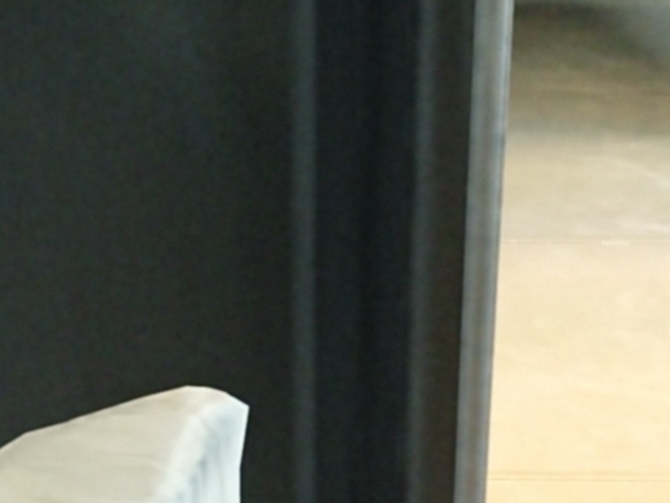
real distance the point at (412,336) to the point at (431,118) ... 19 millimetres
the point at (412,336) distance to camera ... 127 millimetres
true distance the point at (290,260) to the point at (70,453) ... 55 millimetres
